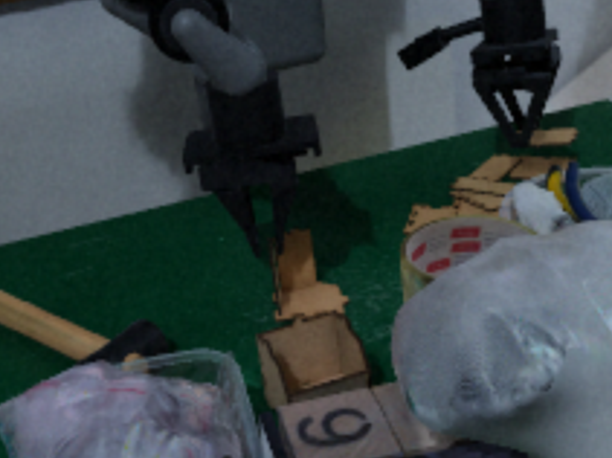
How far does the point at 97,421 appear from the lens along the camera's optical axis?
457 millimetres

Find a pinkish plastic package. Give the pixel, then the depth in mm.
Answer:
(100, 433), 450 mm

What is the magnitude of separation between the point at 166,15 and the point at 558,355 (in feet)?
1.115

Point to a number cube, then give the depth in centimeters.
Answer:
[349, 430], 46.1 centimeters

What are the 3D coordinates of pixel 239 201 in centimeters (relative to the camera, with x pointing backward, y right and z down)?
(-63.4, -5.1, -2.1)

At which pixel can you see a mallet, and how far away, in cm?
[50, 331], 66.3 cm

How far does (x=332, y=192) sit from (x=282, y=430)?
447 mm

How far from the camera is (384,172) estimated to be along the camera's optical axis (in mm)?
924

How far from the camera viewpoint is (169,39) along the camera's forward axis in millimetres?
581

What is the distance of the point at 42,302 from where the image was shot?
0.752 meters

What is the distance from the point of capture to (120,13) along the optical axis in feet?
1.925

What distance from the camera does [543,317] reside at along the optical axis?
1.325ft

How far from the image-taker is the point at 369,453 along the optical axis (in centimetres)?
44.6

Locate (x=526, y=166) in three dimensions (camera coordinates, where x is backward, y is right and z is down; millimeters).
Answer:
(-895, 217, -65)

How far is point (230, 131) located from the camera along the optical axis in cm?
61.6
